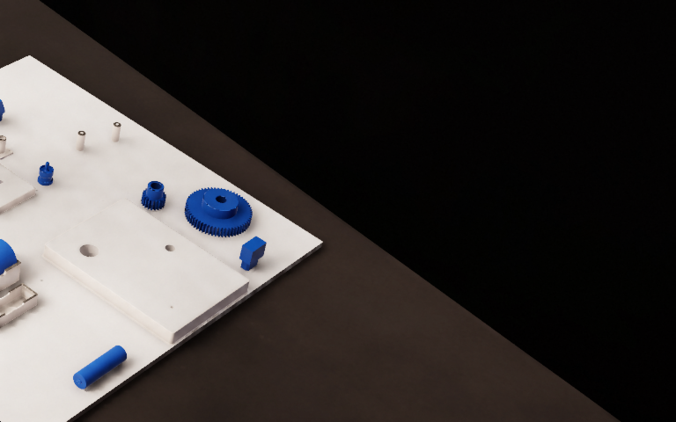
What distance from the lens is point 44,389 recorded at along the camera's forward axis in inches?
50.07

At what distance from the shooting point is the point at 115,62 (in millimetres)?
1672

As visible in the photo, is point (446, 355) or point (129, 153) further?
point (129, 153)

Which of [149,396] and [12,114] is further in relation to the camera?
[12,114]

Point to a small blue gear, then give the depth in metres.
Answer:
[152, 192], 1.471 metres

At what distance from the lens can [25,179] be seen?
4.842 feet

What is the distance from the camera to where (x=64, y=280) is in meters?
1.379

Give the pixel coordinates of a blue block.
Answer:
[250,260]

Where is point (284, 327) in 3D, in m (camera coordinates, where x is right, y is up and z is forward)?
(-0.047, -0.103, 1.402)

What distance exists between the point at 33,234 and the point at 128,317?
13.0cm

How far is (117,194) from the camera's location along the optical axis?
148.7 cm

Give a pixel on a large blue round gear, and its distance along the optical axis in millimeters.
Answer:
[212,205], 1472 millimeters

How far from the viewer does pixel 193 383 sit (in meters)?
1.322

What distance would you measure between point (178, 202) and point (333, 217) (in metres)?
0.153

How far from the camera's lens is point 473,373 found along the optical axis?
1.407m

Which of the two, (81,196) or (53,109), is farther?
(53,109)

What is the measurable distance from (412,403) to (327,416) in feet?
0.261

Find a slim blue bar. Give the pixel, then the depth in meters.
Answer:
[100,367], 1.286 meters

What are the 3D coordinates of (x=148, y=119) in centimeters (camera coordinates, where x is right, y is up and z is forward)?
(-19.1, 9.3, 160.5)

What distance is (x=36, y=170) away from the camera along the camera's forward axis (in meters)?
1.490

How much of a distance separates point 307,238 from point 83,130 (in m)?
0.251
